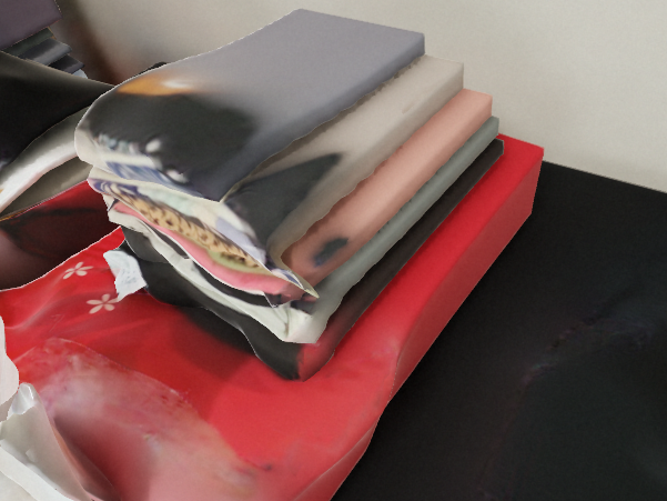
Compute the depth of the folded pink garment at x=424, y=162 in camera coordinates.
0.402 meters.
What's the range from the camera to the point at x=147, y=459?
0.318 meters.
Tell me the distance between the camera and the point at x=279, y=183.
0.348 meters.
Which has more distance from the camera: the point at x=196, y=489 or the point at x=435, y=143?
The point at x=435, y=143.
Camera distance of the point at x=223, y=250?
0.362 meters.
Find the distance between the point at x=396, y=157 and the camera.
0.410 meters.
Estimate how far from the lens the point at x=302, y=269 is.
0.338 meters.
